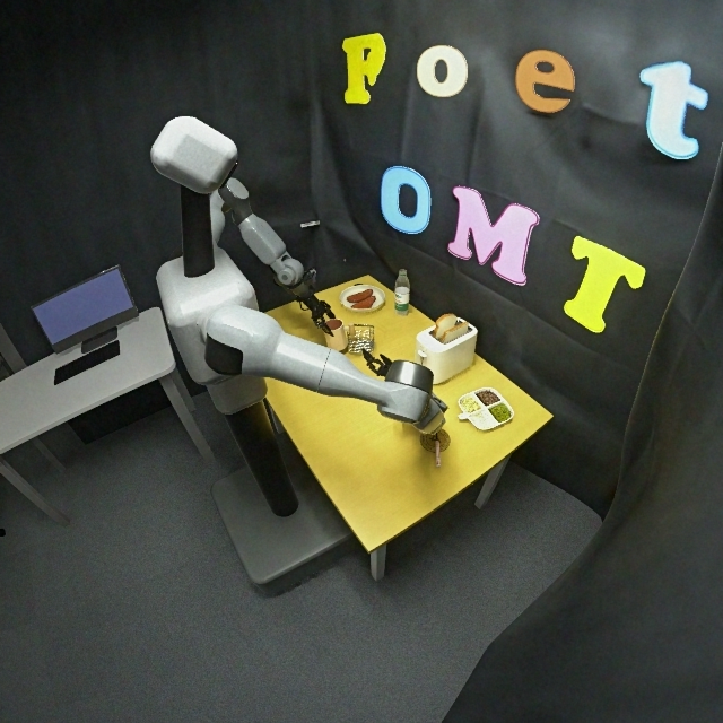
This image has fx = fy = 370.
- the clear plastic bottle at x=402, y=286 depth (meters): 1.6
- the computer monitor at x=95, y=310 camera range (meters): 1.5
- camera range to the spot at pixel x=652, y=331 (meters): 1.0
- the white toaster at x=432, y=356 camera distance (meters): 1.3
- which farther the white plate at x=362, y=287 vs the cream mug at x=333, y=324: white plate
- nearer of the spot at pixel x=112, y=559 and the white divided tray at x=463, y=417: white divided tray at x=463, y=417
- 3D distance between the cream mug at x=333, y=324 and the computer keyboard at x=75, y=369 (meters): 1.3
- the computer keyboard at x=75, y=369 range from camera (meters): 1.5
